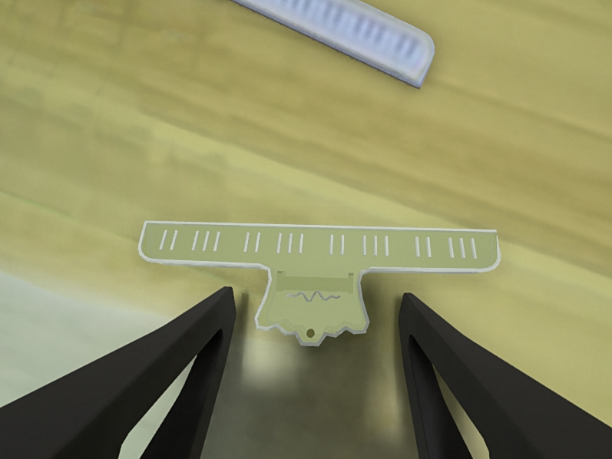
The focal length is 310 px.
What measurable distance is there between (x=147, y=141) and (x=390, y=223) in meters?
0.113

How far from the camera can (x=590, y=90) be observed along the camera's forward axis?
12.4cm

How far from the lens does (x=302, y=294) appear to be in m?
0.116

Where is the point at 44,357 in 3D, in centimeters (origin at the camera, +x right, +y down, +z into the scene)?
(-10.9, 5.5, 14.2)

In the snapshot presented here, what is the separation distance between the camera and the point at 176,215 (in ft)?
0.465

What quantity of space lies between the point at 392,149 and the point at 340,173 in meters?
0.025

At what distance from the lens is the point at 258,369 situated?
0.130m

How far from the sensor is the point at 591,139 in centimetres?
12.1

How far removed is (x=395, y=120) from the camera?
13.4cm

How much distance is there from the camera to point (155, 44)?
152 mm

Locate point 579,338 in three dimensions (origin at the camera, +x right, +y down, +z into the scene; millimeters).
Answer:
(111, 45, 114)

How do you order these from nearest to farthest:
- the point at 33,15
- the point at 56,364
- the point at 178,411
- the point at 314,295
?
the point at 178,411
the point at 314,295
the point at 56,364
the point at 33,15

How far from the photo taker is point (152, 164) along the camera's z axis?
146 mm

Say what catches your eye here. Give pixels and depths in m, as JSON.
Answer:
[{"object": "clear yellow bag clip", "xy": [325, 260], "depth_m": 0.122}]

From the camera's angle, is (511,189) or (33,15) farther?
(33,15)

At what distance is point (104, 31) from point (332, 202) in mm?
131

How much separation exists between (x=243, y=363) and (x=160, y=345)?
6.7cm

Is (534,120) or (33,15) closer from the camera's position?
(534,120)
